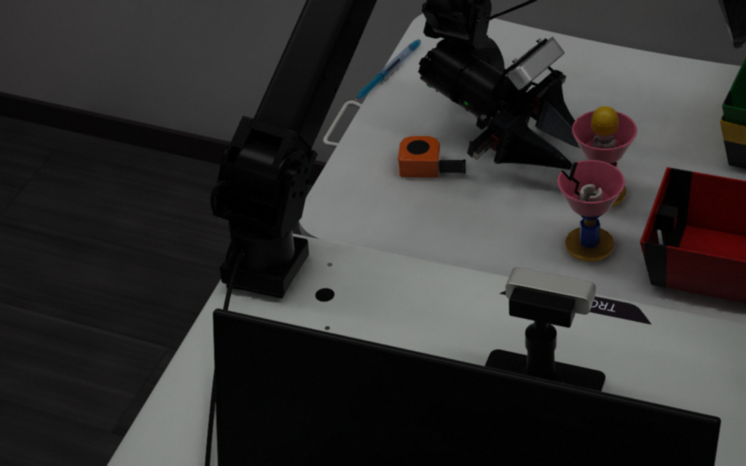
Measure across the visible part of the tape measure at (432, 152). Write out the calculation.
Physical size ≈ 4.9 cm
Endpoints: (432, 136), (432, 177)
Apparent size = 177 - 136 = 41 px
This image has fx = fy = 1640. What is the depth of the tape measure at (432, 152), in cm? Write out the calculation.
Depth = focal length × physical size / apparent size = 1640 × 4.9 / 41 = 196.0 cm
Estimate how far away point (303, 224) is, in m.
1.821
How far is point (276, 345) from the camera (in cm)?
121.6
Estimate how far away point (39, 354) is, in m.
2.630
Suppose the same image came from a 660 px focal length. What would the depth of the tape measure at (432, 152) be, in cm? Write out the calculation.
Depth = focal length × physical size / apparent size = 660 × 4.9 / 41 = 78.9 cm
